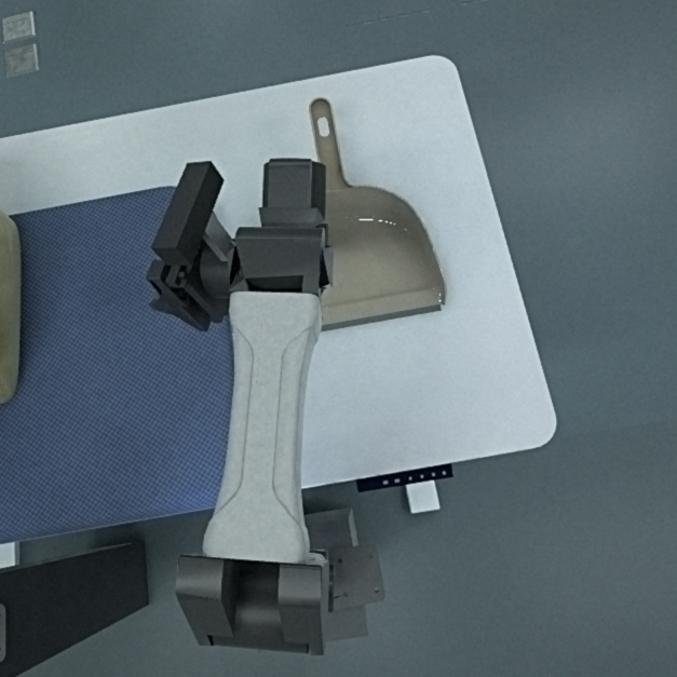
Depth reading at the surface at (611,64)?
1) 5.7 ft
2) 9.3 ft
1
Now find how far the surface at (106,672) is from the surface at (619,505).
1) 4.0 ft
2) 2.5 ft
1
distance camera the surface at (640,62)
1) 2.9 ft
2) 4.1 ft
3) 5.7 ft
3
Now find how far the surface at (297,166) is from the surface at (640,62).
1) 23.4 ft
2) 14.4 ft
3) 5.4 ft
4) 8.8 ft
3
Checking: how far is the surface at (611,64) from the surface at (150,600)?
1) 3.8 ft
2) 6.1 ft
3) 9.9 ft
2
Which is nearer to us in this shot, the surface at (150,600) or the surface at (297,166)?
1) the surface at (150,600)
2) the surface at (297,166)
2
